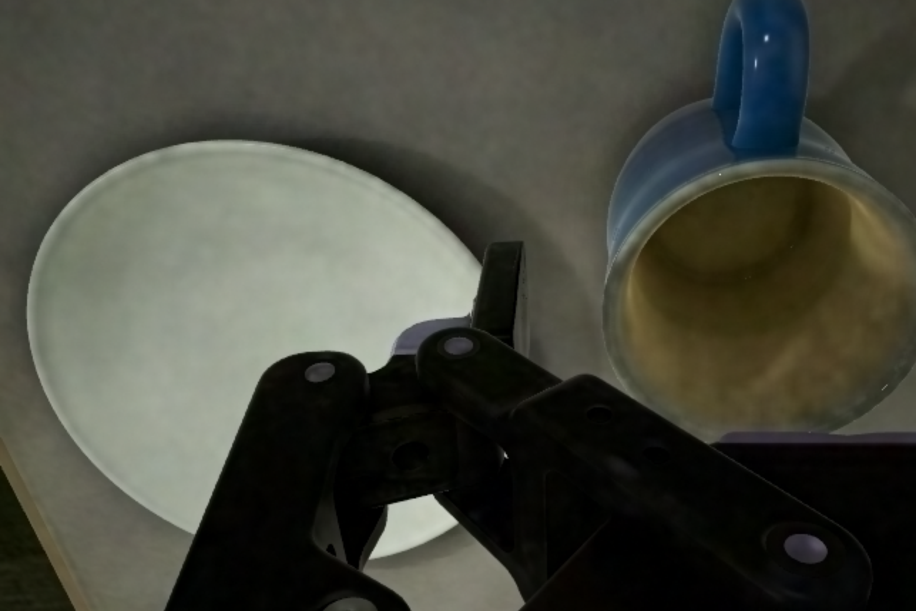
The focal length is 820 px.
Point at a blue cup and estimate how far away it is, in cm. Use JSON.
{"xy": [781, 335], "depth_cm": 19.4}
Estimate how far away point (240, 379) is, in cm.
24.5
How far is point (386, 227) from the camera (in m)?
0.211
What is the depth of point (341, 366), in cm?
11.2
